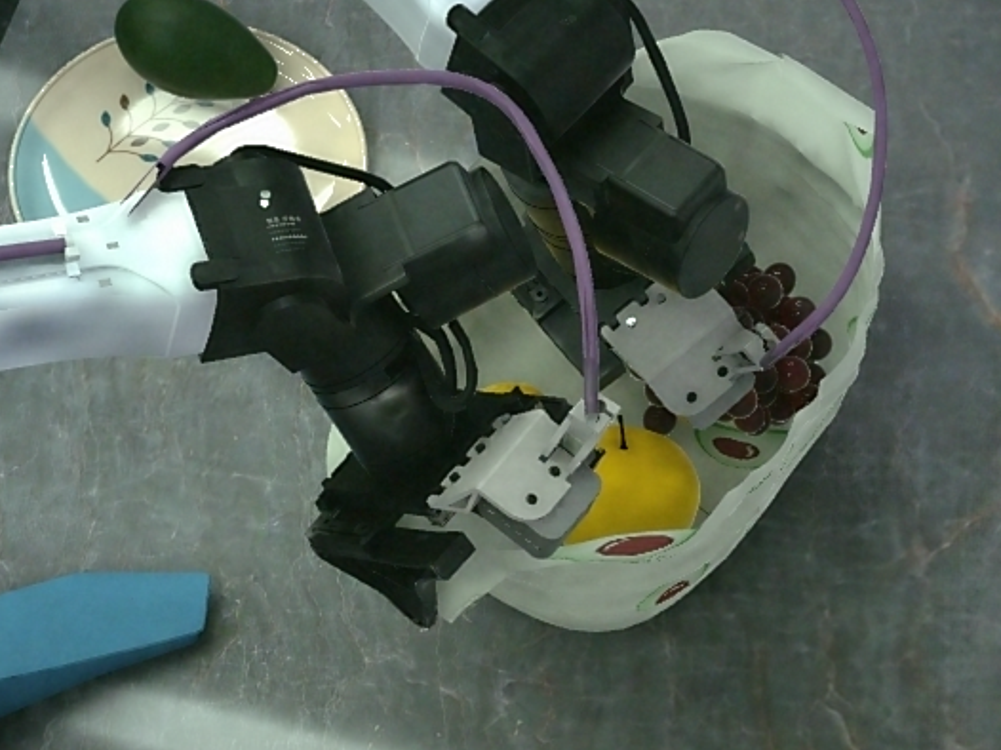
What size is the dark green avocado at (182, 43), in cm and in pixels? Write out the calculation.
Actual span ≈ 10.1 cm
Endpoints: (118, 11), (271, 88)
Apparent span = √((271 − 118)² + (88 − 11)²) = 171 px
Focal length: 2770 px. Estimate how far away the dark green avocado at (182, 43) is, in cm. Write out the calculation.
Distance from the camera = focal length × actual span / apparent span = 2770 × 10.1 / 171 = 163.6 cm
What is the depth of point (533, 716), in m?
1.469
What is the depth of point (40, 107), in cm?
164.8
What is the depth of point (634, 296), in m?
1.441
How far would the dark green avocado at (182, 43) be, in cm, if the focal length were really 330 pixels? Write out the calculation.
Distance from the camera = focal length × actual span / apparent span = 330 × 10.1 / 171 = 19.5 cm
